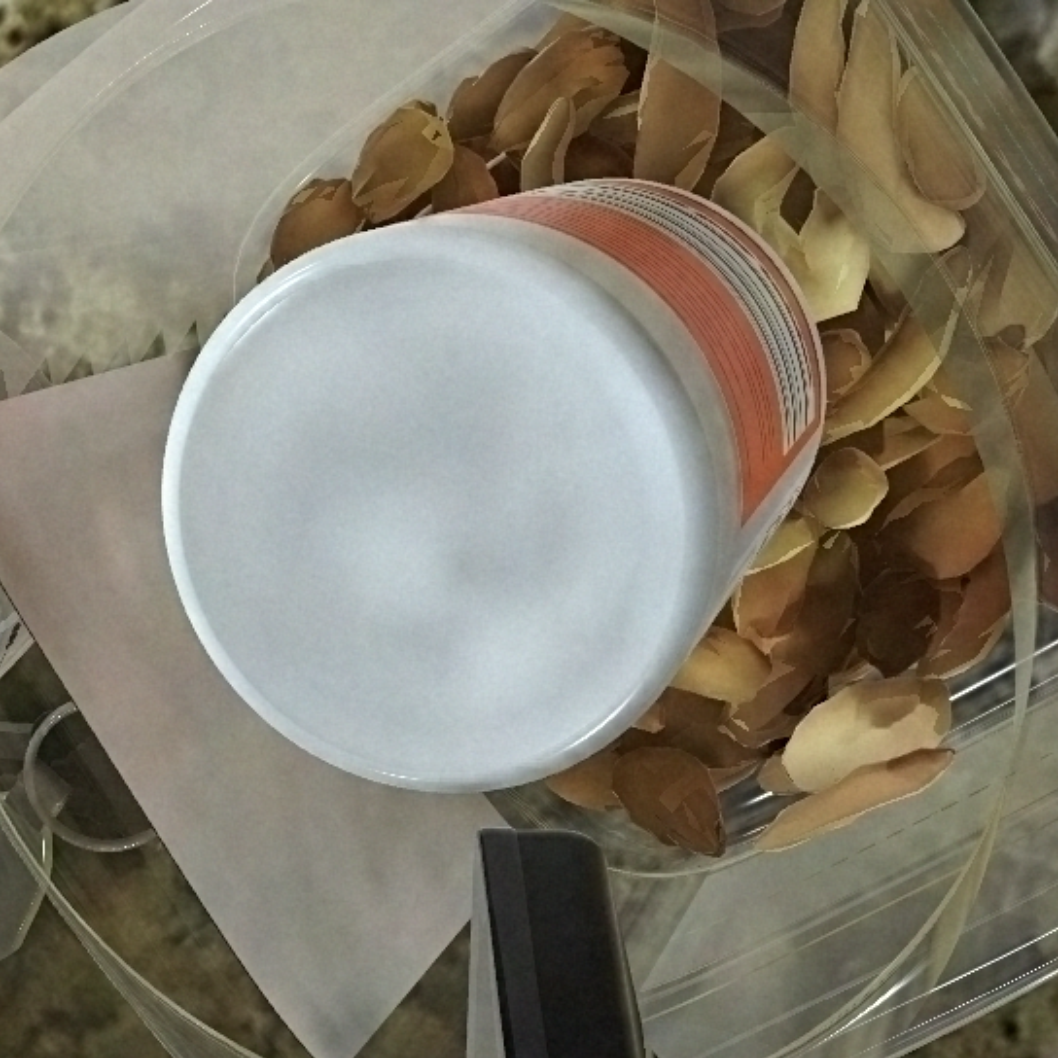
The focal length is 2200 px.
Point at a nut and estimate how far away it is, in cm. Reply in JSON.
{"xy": [846, 489], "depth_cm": 28.1}
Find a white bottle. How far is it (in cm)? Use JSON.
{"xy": [446, 399], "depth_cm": 18.8}
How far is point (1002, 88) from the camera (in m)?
0.268
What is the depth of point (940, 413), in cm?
28.7
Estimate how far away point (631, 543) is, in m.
0.184
